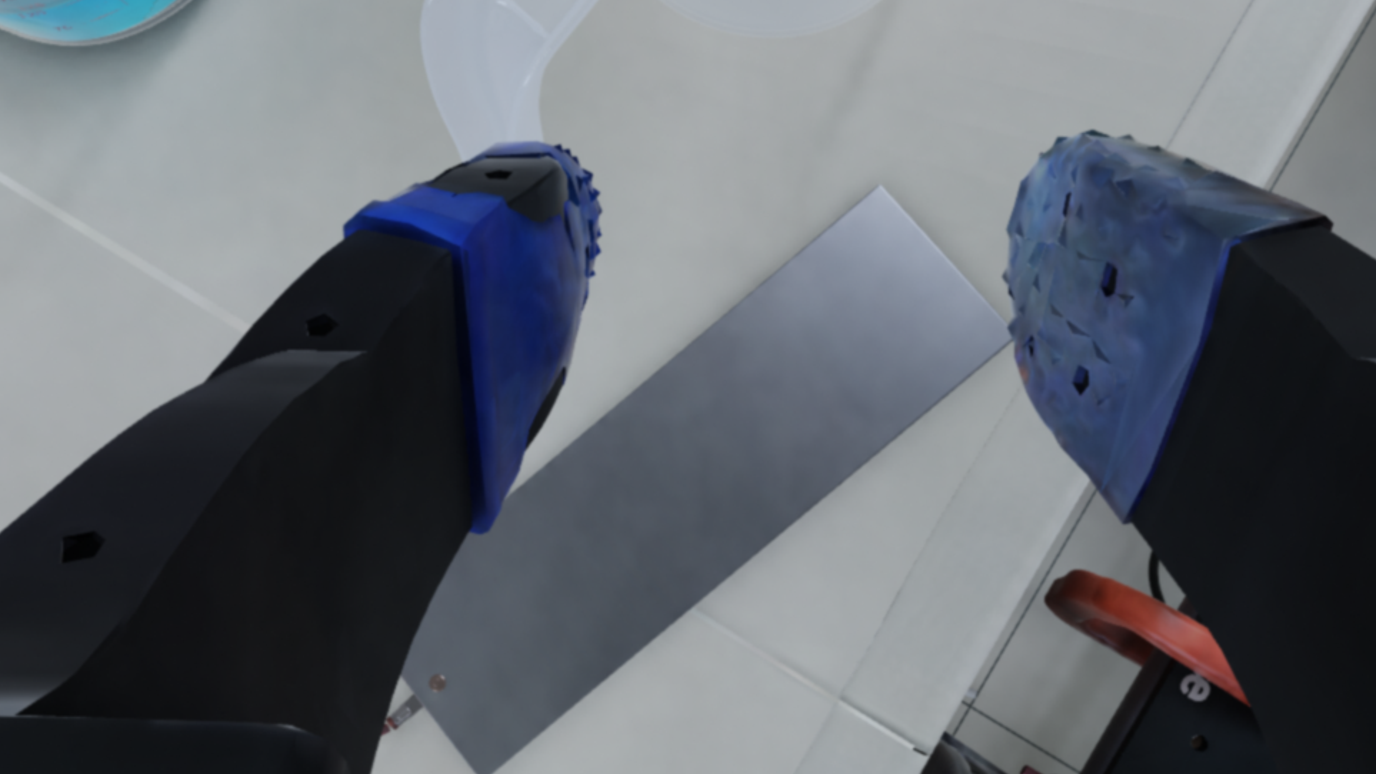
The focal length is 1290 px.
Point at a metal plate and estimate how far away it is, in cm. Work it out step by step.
Pixel: (698, 450)
Endpoints: (601, 417), (732, 574)
Size in pixels = sqrt((732 - 601)**2 + (574 - 417)**2) = 204 px
True size ~ 4.4 cm
Distance from the camera = focal length * true size / size in pixels = 1290 * 4.4 / 204 = 27.8 cm
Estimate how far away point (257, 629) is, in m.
0.07
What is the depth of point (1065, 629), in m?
1.19
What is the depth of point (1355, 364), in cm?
8.1
